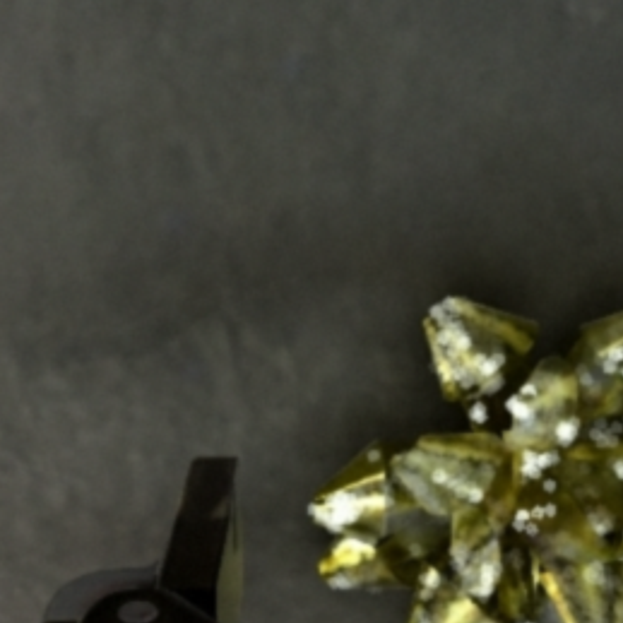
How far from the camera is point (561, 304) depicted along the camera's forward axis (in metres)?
0.172

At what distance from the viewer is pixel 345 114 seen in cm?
16.0

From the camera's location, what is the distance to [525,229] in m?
0.167

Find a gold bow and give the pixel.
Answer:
[537, 458]

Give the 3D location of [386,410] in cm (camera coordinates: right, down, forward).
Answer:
(1.2, 1.6, 18.1)

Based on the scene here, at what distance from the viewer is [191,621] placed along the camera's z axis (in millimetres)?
107

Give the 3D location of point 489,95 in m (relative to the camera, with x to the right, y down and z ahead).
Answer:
(0.026, -0.031, 0.157)

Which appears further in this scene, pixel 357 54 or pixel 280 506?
pixel 280 506

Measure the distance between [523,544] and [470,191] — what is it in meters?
0.060

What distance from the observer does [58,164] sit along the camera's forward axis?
16.4 centimetres

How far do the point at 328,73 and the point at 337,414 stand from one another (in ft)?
0.186

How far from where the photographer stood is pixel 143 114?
16.1 centimetres

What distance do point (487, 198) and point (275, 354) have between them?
0.042m

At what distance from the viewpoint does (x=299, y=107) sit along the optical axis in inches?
6.29

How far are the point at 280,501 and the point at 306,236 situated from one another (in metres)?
0.049

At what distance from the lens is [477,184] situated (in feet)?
0.538
